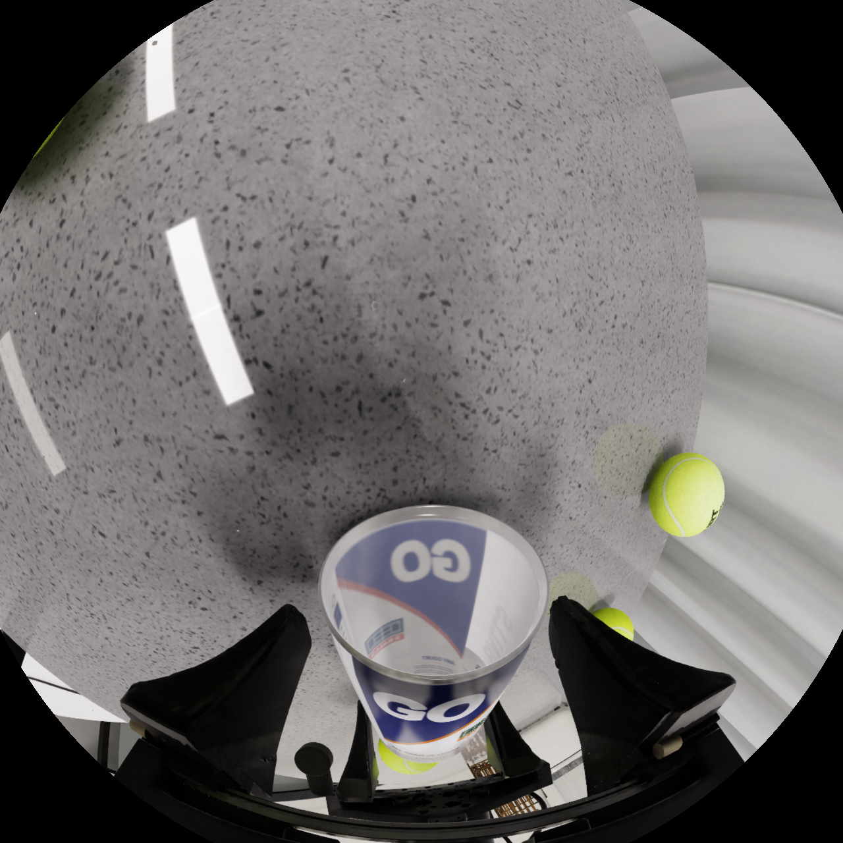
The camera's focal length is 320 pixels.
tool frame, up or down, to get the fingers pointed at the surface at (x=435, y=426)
up
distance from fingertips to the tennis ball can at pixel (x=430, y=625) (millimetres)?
78
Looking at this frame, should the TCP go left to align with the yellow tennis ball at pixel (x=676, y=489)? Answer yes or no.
No
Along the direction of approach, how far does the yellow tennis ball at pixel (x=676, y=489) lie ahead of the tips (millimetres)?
79
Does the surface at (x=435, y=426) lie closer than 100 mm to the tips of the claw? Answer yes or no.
Yes
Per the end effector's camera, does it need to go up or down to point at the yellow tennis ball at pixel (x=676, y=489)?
up
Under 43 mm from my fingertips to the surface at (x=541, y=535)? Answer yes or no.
No
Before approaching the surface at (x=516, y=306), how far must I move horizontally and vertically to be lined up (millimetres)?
33 right, 116 up
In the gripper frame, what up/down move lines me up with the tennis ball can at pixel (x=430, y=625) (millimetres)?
54 down
